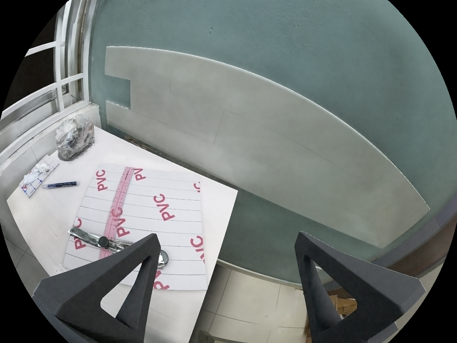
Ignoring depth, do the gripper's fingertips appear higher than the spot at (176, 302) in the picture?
yes
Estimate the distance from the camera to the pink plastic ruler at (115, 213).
about 287 mm
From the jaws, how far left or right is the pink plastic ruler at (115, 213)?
left 249 mm
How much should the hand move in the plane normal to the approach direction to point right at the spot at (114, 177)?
left 299 mm, down 67 mm
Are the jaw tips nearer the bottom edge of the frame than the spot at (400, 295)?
no
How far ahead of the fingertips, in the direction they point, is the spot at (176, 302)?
about 44 mm
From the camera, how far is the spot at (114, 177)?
about 352 mm
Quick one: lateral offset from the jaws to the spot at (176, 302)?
left 93 mm
